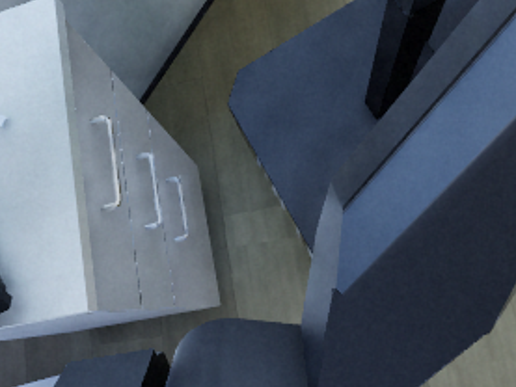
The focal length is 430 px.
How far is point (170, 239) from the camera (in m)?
0.845
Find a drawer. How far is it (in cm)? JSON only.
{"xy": [189, 281], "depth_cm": 90.9}
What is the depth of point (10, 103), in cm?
53.5
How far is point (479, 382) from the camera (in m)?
1.043
